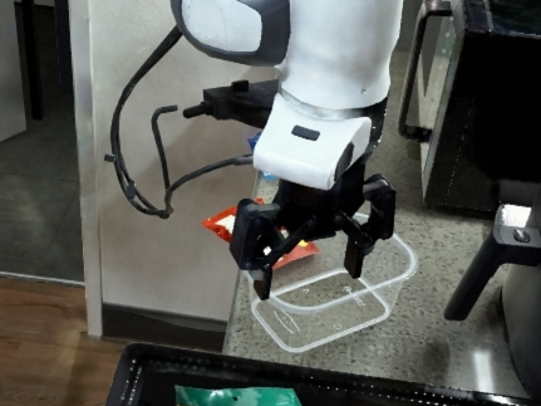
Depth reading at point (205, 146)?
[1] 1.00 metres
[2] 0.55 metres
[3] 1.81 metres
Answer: 3
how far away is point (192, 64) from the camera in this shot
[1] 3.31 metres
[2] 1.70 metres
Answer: 2
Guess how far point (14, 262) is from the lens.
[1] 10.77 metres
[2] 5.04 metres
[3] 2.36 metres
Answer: 3
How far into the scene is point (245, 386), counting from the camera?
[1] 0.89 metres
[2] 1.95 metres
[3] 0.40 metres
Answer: 1
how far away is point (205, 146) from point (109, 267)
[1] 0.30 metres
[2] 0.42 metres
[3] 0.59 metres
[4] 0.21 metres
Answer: 2
